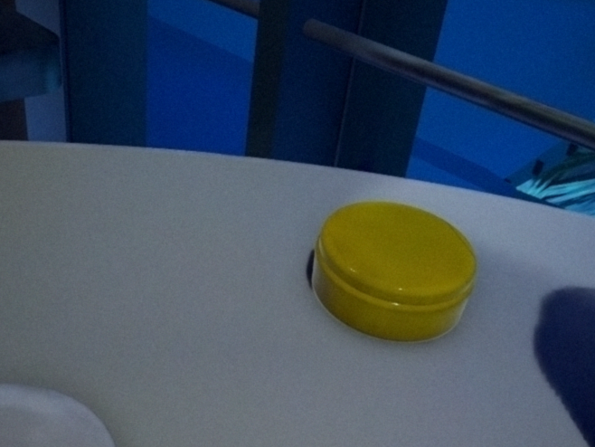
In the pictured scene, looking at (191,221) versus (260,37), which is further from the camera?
(260,37)

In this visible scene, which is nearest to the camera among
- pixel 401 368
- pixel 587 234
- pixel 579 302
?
pixel 401 368

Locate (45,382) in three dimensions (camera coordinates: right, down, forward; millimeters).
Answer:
(-50, 31, 128)

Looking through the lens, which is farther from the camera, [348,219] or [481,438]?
[348,219]

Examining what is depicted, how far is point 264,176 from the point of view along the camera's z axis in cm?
20.8

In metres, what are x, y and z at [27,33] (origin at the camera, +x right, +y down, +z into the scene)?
(-0.140, -0.098, 0.331)

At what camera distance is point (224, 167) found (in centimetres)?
20.9

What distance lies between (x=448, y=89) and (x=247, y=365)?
0.763 meters

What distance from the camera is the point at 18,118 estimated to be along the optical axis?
0.830 meters

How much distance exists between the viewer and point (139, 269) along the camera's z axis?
0.527 feet

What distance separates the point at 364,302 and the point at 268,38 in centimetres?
89.6

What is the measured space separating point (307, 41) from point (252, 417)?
93.4 centimetres

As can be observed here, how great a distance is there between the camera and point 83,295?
0.150 metres

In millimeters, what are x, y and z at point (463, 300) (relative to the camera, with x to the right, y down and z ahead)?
(39, 18, 151)

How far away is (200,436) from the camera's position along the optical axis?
122mm

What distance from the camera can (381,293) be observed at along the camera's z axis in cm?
14.4

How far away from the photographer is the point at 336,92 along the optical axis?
3.676 ft

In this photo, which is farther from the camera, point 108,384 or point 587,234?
point 587,234

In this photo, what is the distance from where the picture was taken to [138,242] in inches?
6.70

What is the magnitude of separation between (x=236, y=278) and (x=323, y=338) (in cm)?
2.9

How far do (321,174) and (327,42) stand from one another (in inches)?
30.91

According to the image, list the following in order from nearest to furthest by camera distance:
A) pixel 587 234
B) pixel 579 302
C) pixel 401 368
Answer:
pixel 401 368 < pixel 579 302 < pixel 587 234
